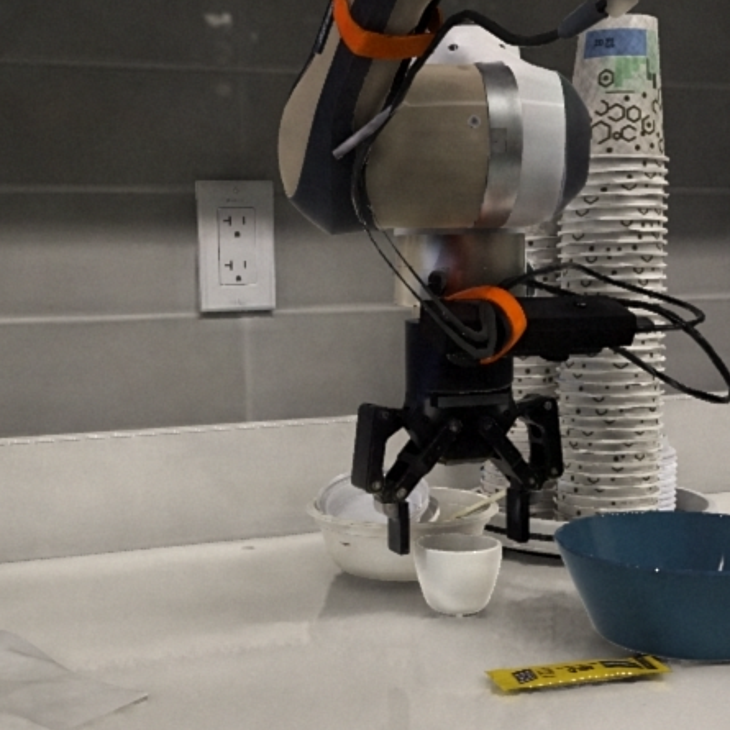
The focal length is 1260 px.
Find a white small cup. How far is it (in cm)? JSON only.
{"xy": [463, 589], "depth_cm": 87.4}
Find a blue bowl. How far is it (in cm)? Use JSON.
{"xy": [714, 573], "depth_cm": 74.3}
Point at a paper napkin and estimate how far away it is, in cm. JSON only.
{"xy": [23, 691], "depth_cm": 73.8}
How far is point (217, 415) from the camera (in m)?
1.134
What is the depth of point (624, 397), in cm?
101.8
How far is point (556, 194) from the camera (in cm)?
73.3
